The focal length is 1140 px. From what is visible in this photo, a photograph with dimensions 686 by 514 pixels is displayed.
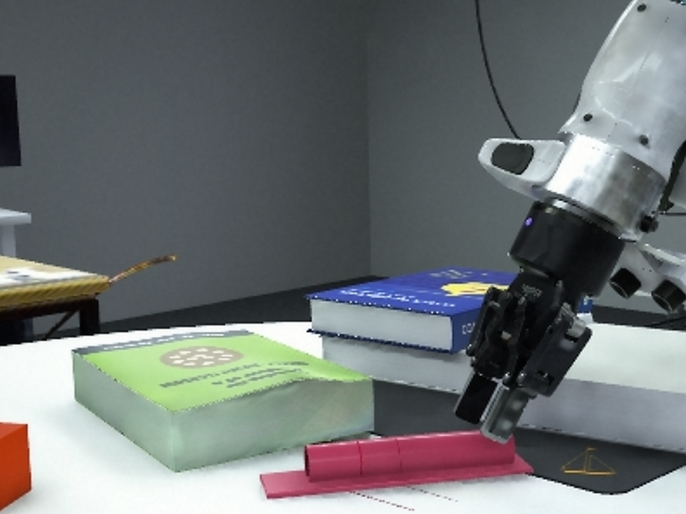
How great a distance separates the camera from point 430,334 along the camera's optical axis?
1.051m

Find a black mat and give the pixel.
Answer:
(626, 468)

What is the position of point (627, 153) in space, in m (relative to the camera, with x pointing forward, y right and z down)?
(0.797, 0.200, -0.073)

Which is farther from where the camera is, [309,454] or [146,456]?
[146,456]

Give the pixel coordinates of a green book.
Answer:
(260, 386)

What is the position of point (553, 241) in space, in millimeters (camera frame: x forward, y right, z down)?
(808, 149, -11)

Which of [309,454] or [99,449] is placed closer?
[309,454]

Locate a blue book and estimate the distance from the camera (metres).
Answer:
[433, 295], 1.136 metres

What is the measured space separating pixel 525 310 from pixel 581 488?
0.131m

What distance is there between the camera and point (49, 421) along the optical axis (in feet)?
3.285

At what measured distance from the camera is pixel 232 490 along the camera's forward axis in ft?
2.661

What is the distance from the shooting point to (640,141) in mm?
810

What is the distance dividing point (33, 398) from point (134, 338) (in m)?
0.273

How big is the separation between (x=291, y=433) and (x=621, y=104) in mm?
354

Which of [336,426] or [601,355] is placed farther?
[601,355]

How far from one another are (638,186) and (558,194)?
0.056 meters

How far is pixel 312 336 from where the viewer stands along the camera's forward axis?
1.331 metres

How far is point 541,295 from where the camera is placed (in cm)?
82.0

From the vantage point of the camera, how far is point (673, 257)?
81.8 cm

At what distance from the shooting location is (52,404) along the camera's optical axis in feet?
3.474
